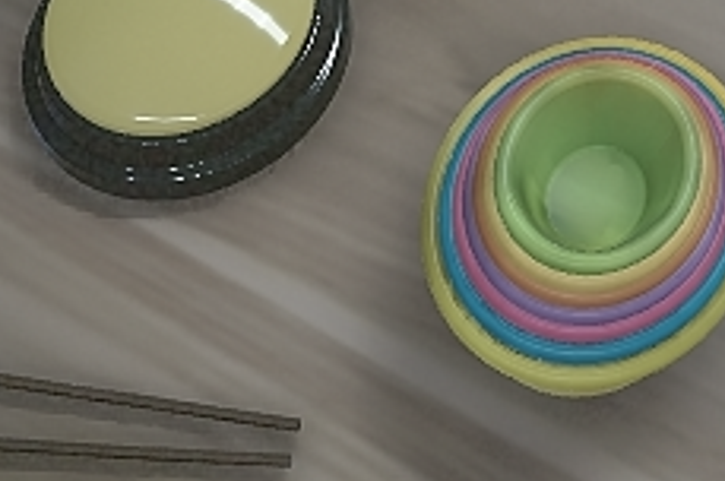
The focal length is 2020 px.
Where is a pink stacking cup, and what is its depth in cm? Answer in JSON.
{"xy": [587, 337], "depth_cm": 49.6}
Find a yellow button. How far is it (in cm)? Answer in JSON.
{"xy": [242, 71], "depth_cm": 55.0}
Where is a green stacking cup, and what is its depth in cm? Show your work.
Position in the image: (558, 197)
Edge pixels: (494, 169), (702, 169)
Size in the image = 702 - 494 = 208 px
Actual size: about 5.2 cm
Distance from the camera = focal length * actual size / size in the image = 2020 * 5.2 / 208 = 50.5 cm
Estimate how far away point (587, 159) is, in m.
0.524
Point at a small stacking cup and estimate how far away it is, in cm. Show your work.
Position in the image: (701, 204)
Edge pixels: (482, 177), (711, 177)
Size in the image = 711 - 482 = 229 px
Actual size: about 5.7 cm
Distance from the camera = focal length * actual size / size in the image = 2020 * 5.7 / 229 = 50.3 cm
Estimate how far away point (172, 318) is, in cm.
54.7
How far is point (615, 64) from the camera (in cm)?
51.5
